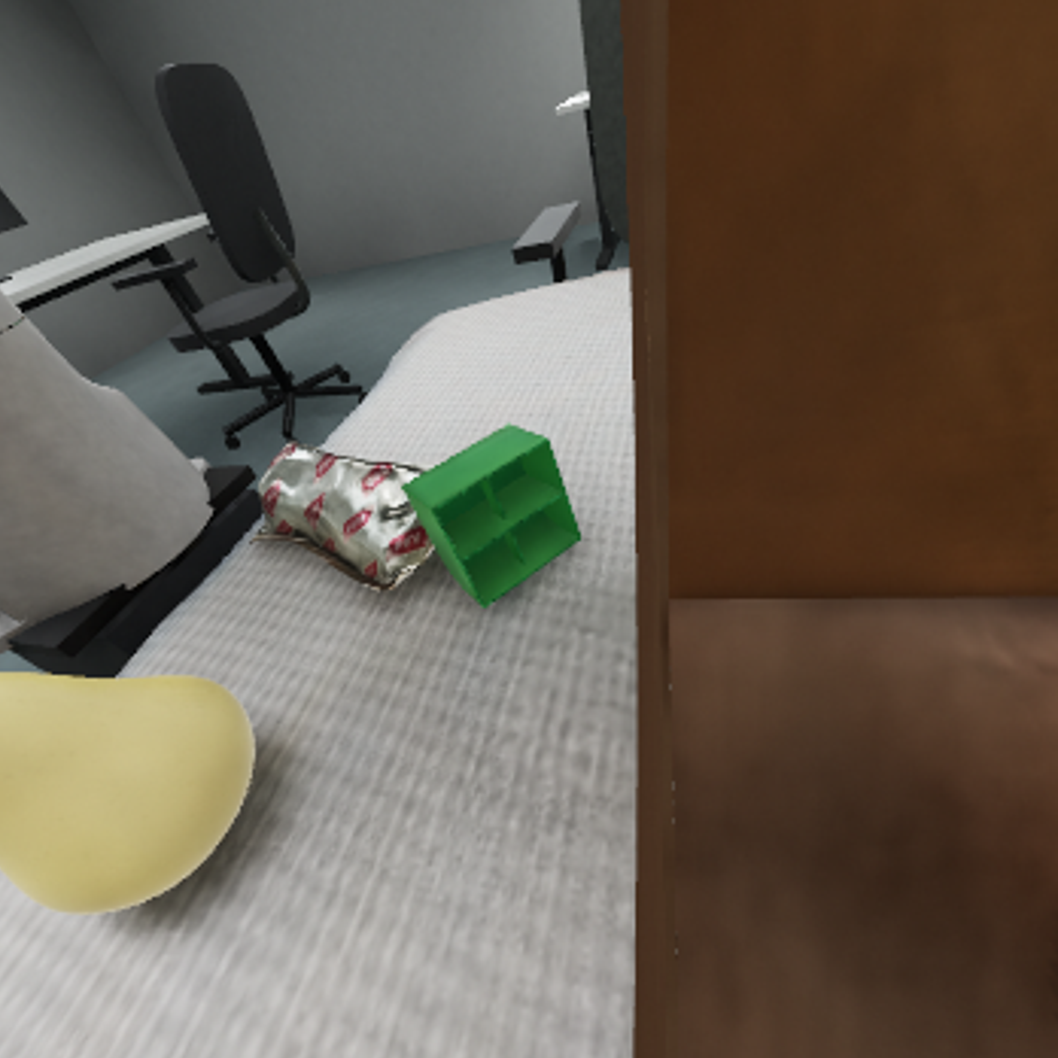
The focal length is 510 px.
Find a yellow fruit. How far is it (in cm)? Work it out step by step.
Pixel: (153, 779)
Endpoints: (50, 674), (50, 909)
Apparent size = 909 − 674 = 235 px
Real size ≈ 6.9 cm
Distance = focal length × real size ÷ apparent size = 510 × 6.9 ÷ 235 = 15.0 cm
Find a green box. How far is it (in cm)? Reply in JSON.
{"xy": [518, 478], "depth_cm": 27.7}
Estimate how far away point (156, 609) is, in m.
0.330
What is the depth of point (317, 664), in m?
0.251
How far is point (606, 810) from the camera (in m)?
0.176
